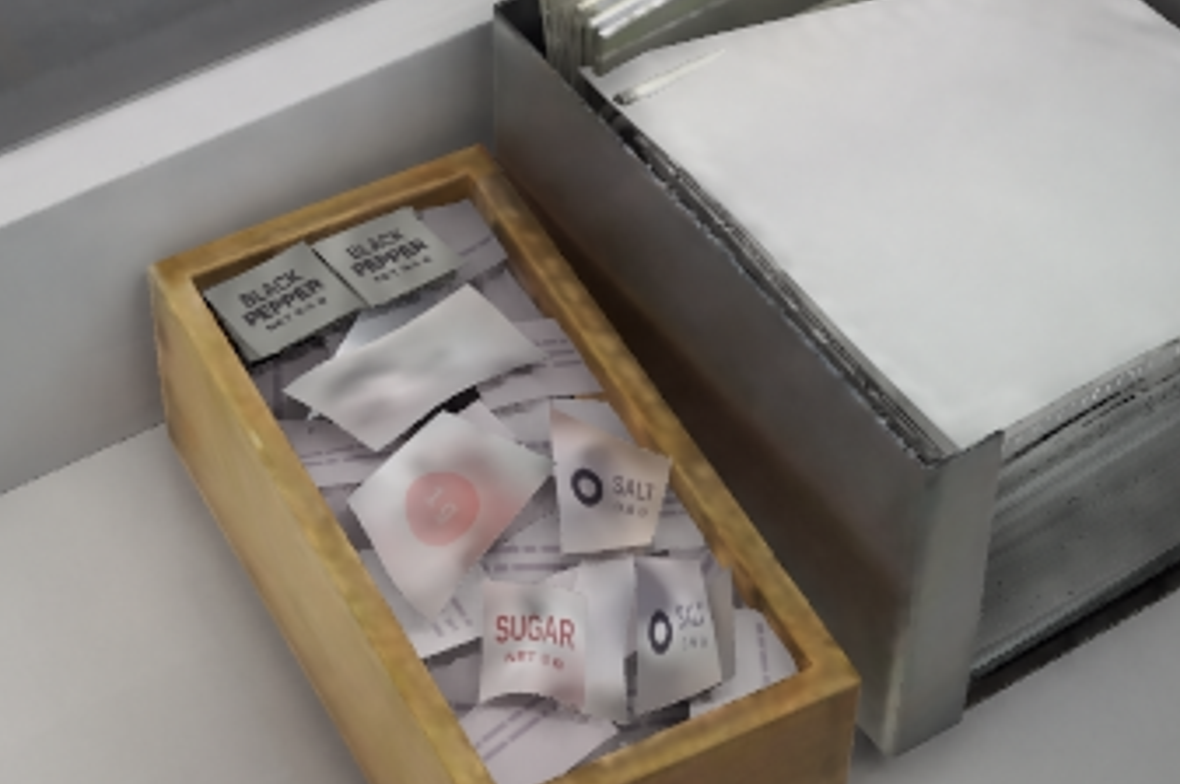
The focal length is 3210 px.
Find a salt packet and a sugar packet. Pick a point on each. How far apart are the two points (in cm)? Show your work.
Salt packet: at (621, 491), depth: about 71.2 cm
Sugar packet: at (516, 628), depth: about 68.6 cm
Difference across the image: about 3.7 cm
Depth difference = 71.2 - 68.6 = 2.6 cm
Total distance = sqrt(difference across the image^2 + depth difference^2) = sqrt(3.7^2 + 2.6^2) = 4.5 cm
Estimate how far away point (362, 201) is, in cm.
77.3
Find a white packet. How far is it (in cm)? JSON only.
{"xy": [456, 327], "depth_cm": 74.5}
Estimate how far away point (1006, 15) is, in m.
0.750
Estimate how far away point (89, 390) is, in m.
0.785
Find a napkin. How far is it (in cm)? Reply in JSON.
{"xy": [1062, 215], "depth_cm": 70.6}
